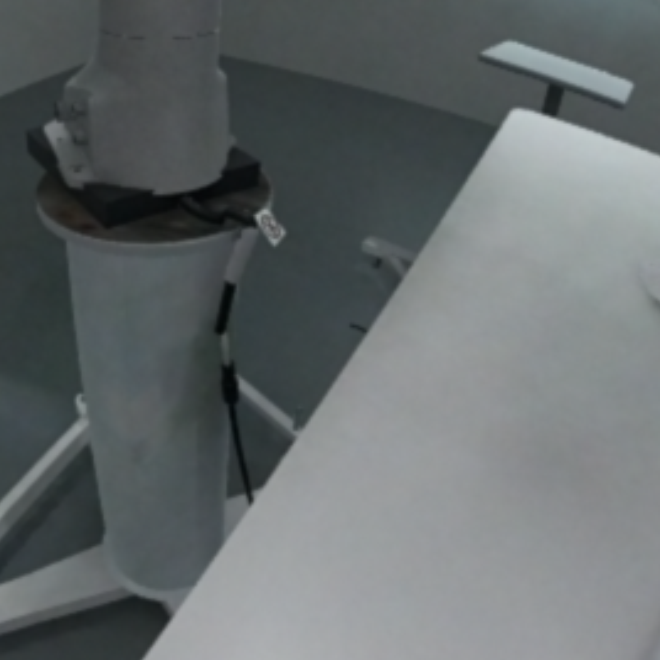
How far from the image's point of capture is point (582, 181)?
0.78 metres

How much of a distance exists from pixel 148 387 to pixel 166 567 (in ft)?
1.19

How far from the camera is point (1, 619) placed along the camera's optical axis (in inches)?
34.11

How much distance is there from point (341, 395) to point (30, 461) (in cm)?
103.1

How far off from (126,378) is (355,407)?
1.152 feet

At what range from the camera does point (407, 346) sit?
18.75 inches

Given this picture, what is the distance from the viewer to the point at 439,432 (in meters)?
0.41

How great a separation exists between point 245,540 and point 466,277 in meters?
0.32

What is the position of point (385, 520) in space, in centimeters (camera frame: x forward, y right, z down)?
(35.4, 3.0, 10.3)

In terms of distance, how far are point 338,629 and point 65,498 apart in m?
1.03

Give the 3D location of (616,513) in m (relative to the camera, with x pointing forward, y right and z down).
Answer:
(0.376, 0.175, 0.111)

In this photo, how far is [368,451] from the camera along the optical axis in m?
0.39

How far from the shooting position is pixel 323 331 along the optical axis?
1.70m

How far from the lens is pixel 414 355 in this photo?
0.47m

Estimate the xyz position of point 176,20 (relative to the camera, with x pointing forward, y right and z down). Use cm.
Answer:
(50.5, -12.4, -25.4)

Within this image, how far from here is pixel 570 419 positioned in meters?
0.44

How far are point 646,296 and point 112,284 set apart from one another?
503 millimetres

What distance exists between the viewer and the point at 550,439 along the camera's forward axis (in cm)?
42.0

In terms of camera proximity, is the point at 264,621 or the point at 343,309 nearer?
the point at 264,621
